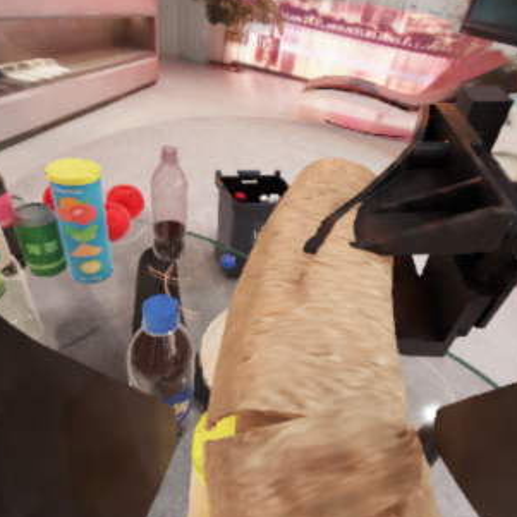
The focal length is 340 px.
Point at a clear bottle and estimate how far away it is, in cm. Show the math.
Pixel: (172, 210)
Opposite edges: (169, 145), (169, 261)
Span in pixels = 261 - 145 = 116 px
Actual span ≈ 21.4 cm
Depth = focal length · actual span / span in pixels = 340 · 21.4 / 116 = 62.7 cm
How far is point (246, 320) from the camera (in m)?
0.129
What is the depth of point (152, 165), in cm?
184.8
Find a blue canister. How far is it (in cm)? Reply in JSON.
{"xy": [88, 248], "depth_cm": 55.2}
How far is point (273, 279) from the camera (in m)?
0.139
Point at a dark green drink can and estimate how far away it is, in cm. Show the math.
Pixel: (38, 220)
Opposite edges: (30, 202), (49, 276)
Span in pixels = √((49 - 30)² + (276 - 202)²) = 76 px
Actual span ≈ 12.3 cm
Depth = focal length · actual span / span in pixels = 340 · 12.3 / 76 = 55.0 cm
